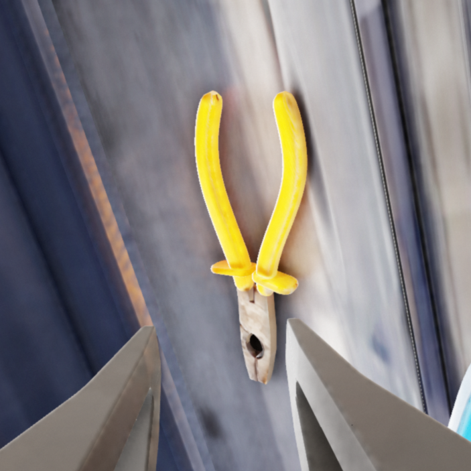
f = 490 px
pre-approach gripper alignment for the yellow pliers at [208, 112] (inches) = 0 to the left; 1 up
axial distance tip to the yellow pliers at [208, 112] (inches) = 5
the surface at [465, 236] horizontal side vs hand = right
L/R of the surface at [243, 55] w.r.t. gripper = right
the surface at [465, 236] distance to camera (inches) = 8
claw tip to the surface at [446, 200] distance (inches) = 5
